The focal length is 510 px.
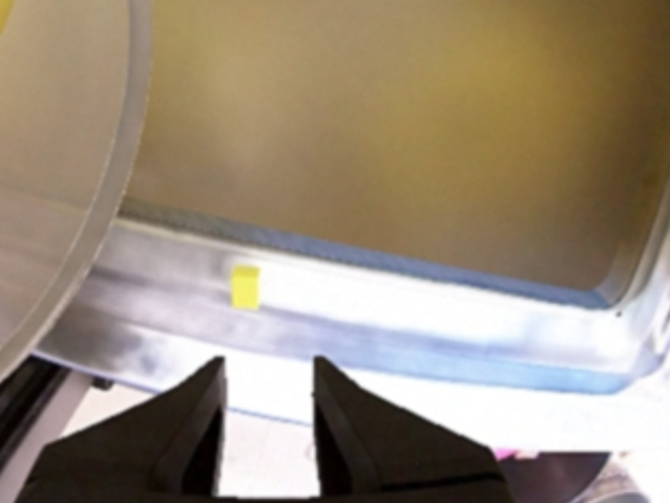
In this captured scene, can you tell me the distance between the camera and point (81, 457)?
0.206 feet

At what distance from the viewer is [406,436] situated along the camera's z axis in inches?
3.12

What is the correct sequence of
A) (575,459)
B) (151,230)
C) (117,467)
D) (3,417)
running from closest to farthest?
(117,467) → (151,230) → (3,417) → (575,459)

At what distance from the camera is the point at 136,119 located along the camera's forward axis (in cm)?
13.1

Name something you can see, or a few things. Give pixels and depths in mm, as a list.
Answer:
- sink basin (654, 196): 190 mm

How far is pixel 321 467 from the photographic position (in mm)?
121

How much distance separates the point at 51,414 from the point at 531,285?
0.623 m

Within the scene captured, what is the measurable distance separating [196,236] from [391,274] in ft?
0.242

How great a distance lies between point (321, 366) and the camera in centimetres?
12.8

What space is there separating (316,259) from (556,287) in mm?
111

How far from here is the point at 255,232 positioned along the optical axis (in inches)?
7.46

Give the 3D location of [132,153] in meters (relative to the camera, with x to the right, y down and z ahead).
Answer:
(-0.057, -0.027, 0.132)

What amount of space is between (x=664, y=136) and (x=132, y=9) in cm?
21.5

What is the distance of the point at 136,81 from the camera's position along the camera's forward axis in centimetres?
13.1

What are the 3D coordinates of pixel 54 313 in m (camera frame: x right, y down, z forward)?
(-0.078, 0.019, 0.125)

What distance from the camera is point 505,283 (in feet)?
0.669

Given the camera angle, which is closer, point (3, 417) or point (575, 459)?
point (3, 417)

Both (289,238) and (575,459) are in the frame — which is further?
(575,459)
